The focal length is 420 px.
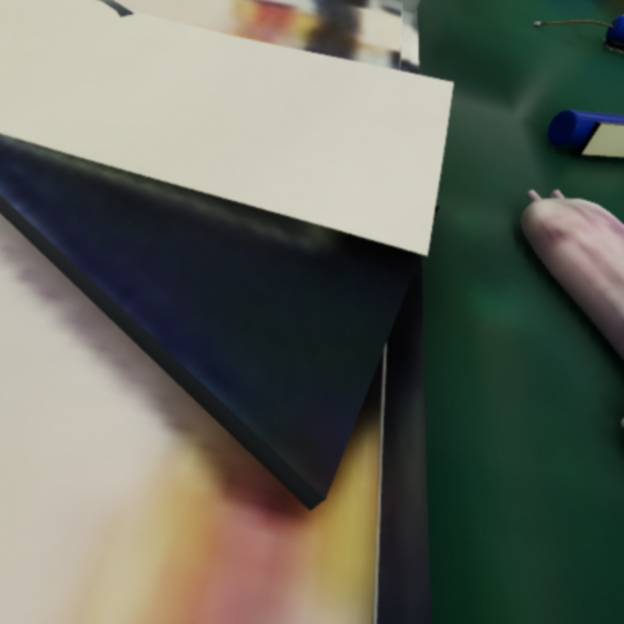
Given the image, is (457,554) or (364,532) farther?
(457,554)

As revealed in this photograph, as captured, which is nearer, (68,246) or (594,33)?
(68,246)

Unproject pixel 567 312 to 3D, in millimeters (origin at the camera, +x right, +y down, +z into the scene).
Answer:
(93, -3, 180)

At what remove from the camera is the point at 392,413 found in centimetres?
11.7

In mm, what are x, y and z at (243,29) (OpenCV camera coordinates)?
(-41, -156, 210)

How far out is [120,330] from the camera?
10.2 centimetres

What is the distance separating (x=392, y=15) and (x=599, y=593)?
0.988ft

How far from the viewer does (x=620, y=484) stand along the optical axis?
5.70 inches

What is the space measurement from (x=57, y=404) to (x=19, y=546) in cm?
2.6

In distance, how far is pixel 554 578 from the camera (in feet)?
0.407

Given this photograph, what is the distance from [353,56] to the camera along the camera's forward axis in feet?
0.723

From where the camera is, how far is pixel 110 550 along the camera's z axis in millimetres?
79

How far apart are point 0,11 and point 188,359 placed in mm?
176

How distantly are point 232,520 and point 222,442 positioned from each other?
0.050 ft

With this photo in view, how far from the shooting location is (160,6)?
20.4cm

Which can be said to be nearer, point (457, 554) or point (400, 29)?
point (457, 554)

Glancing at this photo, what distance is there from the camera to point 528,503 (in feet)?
0.436
